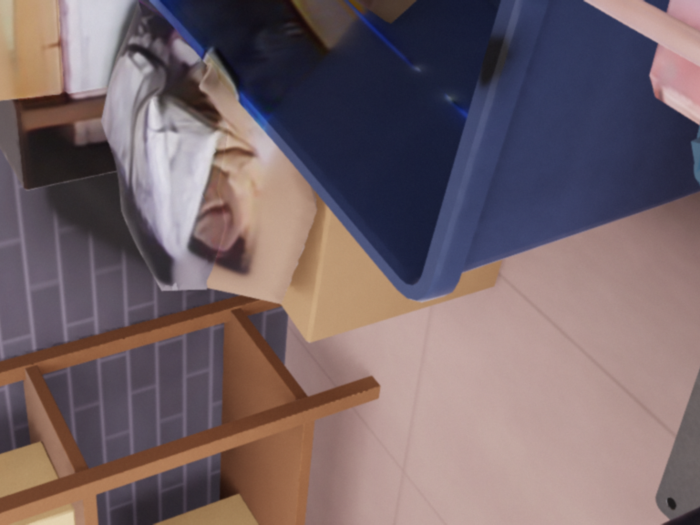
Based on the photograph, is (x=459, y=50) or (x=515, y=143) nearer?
(x=515, y=143)

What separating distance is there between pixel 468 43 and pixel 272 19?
0.859ft

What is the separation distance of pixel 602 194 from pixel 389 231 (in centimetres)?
22.4

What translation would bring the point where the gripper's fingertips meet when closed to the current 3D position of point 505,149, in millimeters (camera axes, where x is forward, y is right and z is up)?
(893, 145, 86)

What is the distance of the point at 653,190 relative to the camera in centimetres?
117.8

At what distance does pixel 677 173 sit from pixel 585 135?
0.638ft

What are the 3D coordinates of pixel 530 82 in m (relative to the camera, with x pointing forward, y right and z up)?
(0.942, 0.157, 0.156)

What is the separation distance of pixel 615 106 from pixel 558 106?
0.081m

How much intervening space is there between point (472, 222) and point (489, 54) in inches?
7.00

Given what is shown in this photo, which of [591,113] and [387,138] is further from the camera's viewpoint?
[387,138]

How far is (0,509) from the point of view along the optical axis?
182.6 cm

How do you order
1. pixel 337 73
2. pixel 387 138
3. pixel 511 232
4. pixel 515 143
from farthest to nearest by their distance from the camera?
pixel 337 73
pixel 387 138
pixel 511 232
pixel 515 143

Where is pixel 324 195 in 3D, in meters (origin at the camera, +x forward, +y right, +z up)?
(1.186, -0.029, 0.074)

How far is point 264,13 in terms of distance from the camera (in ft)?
4.727

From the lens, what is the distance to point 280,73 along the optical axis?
1.339 m

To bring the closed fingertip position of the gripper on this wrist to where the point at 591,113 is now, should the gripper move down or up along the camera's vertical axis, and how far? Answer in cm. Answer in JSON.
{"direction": "up", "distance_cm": 12.4}

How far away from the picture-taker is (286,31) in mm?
1413

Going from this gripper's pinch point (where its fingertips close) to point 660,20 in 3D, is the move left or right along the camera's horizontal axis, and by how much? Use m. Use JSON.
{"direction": "right", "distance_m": 0.147}

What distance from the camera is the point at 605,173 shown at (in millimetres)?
1104

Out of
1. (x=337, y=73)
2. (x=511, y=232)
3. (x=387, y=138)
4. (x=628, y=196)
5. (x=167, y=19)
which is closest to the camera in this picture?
(x=511, y=232)

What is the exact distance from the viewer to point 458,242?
1.015 metres

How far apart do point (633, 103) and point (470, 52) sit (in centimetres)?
40.9

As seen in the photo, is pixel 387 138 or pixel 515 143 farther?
pixel 387 138

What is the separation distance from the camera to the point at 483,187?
97.7 cm

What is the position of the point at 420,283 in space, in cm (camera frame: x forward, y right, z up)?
(105.8, 6.9, -2.0)

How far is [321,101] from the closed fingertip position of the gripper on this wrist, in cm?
122.0

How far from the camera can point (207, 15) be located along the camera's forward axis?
1.425 m
